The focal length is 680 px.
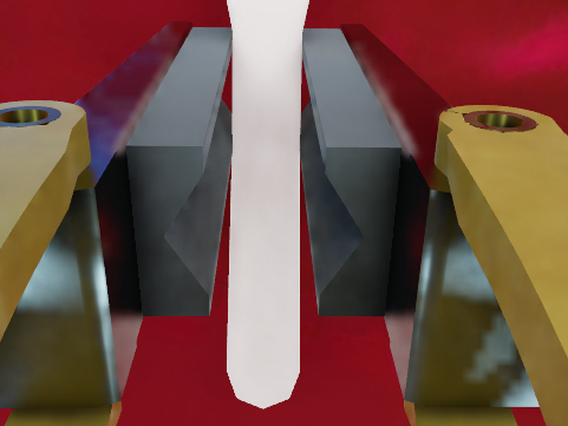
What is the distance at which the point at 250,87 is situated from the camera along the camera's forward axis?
122 mm

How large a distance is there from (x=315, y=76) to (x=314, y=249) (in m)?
0.025

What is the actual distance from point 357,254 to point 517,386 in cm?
2.1

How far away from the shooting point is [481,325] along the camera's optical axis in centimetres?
6.1

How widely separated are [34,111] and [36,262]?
0.84 inches

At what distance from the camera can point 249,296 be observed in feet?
0.454

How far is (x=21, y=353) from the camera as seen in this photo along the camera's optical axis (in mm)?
61

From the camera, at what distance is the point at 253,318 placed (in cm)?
14.0

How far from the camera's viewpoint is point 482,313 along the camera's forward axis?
0.197 ft

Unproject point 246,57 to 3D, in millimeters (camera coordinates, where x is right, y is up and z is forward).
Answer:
(-6, 27, 120)

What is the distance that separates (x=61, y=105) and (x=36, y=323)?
0.063 feet

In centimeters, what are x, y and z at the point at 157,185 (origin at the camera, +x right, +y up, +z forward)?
(-1.3, 0.3, 7.0)

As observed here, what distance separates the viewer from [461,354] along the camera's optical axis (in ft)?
0.203

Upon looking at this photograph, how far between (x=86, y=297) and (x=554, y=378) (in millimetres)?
41

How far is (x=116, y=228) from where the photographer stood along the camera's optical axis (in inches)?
2.49

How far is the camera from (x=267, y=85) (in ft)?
0.400

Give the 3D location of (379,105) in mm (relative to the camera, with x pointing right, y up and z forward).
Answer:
(11, 13, 82)

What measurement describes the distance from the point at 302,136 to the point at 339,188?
55 mm
